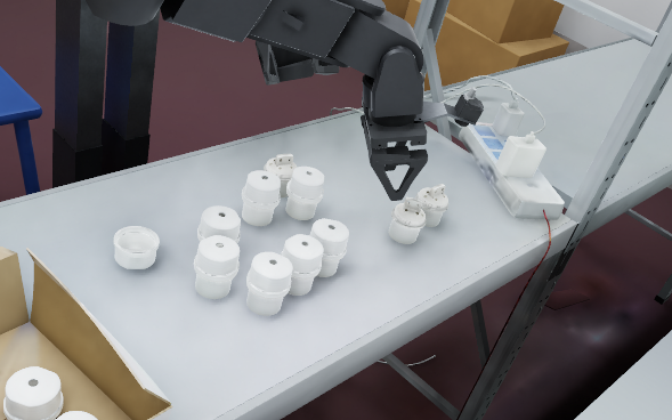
> Tell me: point (291, 166) or the white lamp holder cap at (224, 260), which is nearer the camera?
the white lamp holder cap at (224, 260)
> What is the distance between the camera and point (225, 251)? (in meters)
0.82 m
> Is point (267, 245) out past 2 m from the camera?
no
> Which one is deeper in the image, point (259, 235) or point (94, 373)?
point (259, 235)
> What distance is there between the white lamp holder cap at (224, 260) and point (267, 245)? (in meters)
0.14 m
> the depth at point (455, 154)? (in meters)
1.26 m
> depth of point (594, 365)
(in meters)
2.03 m
> what's the real distance point (594, 365) to point (225, 251)
(in meters)
1.52 m
